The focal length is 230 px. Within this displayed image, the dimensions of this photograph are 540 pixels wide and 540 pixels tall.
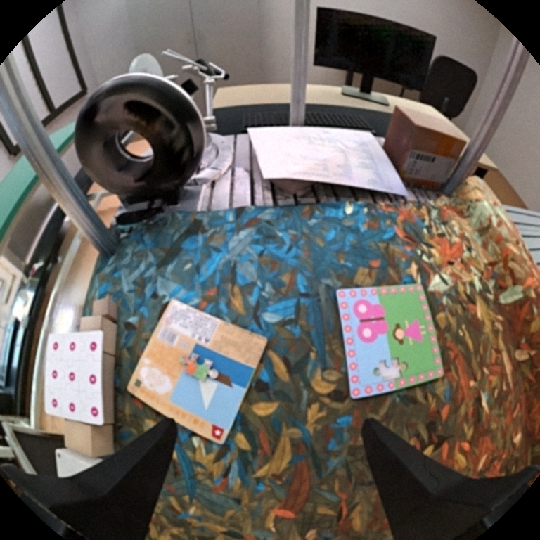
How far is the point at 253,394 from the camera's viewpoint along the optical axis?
0.823 ft

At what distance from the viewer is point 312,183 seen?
0.433 metres

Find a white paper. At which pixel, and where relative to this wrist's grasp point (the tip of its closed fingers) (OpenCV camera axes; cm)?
[373,166], offset (21.3, -28.4, 32.8)

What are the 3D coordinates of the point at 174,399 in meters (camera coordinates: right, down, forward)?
(-0.118, 0.159, 0.240)

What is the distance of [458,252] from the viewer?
0.348 metres

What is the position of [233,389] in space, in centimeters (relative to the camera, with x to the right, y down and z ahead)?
(-4.4, 14.2, 24.9)

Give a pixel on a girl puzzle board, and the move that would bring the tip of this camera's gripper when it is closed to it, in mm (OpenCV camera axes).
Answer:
[399, 325], offset (180, 4, 197)

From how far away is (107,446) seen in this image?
7.46 inches

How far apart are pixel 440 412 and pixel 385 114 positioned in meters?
1.024

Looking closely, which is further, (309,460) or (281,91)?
(281,91)

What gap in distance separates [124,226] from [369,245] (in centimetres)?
44.9

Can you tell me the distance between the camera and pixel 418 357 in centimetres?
25.8

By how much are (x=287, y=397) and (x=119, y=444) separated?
242mm

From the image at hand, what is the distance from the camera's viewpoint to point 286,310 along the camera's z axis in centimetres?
30.6

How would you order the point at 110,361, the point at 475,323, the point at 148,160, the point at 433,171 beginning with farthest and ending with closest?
the point at 433,171 > the point at 148,160 > the point at 475,323 > the point at 110,361

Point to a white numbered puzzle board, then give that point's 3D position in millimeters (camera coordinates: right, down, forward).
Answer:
(68,377), at (-261, 139, 200)

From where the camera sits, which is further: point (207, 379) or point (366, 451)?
point (207, 379)

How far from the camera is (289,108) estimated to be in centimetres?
71.7

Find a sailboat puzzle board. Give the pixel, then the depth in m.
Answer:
[227,345], 0.277 m

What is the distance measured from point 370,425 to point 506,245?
48.5cm

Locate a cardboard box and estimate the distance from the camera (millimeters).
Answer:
(434, 144), 348 millimeters

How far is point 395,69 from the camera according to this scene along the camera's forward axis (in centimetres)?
67.5
